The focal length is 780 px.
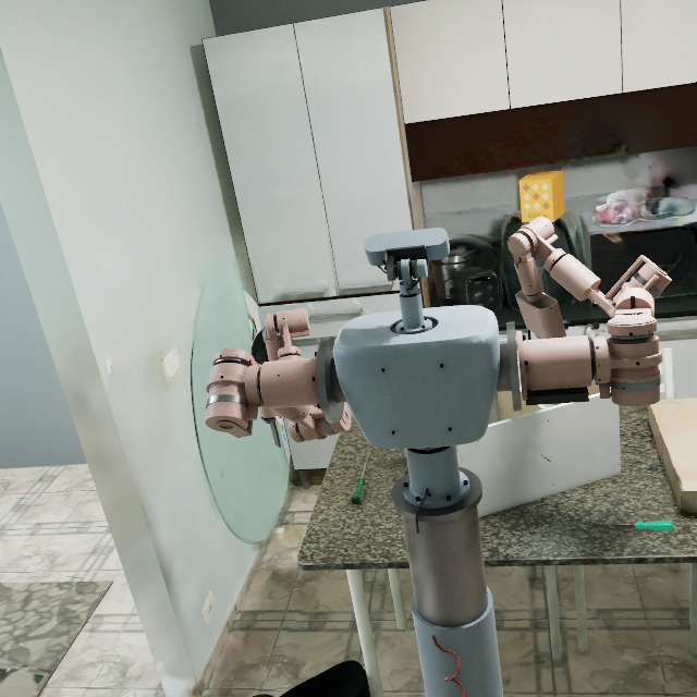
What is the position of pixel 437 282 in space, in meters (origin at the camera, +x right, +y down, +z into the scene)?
(0.365, -0.271, 3.211)

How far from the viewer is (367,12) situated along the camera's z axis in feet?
9.113

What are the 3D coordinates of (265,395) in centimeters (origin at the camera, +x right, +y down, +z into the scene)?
(-16.2, 9.2, 151.7)

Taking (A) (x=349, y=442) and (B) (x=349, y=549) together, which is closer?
(B) (x=349, y=549)

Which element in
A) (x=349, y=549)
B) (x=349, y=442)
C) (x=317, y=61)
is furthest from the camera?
(x=317, y=61)

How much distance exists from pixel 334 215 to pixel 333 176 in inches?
5.92

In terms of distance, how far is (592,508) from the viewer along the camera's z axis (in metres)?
1.977

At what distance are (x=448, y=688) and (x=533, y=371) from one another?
759mm

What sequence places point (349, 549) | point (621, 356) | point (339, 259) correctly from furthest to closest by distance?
point (339, 259), point (349, 549), point (621, 356)

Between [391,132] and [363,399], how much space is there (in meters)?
1.753

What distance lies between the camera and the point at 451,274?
3112mm

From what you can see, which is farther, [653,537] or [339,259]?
[339,259]

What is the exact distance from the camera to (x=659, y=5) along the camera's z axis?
2718mm

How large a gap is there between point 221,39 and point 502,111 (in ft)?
3.552

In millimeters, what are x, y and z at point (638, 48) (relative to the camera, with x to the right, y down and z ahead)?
(1033, -1068, 2781)

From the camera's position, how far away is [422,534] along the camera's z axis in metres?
1.557

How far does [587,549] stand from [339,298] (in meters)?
1.681

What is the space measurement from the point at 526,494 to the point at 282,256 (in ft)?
5.164

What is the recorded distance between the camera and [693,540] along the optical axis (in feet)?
5.922

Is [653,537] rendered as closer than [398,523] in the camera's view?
Yes

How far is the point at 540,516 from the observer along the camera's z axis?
1978 millimetres

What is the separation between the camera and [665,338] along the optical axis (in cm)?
298.0

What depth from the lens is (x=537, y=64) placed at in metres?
2.856
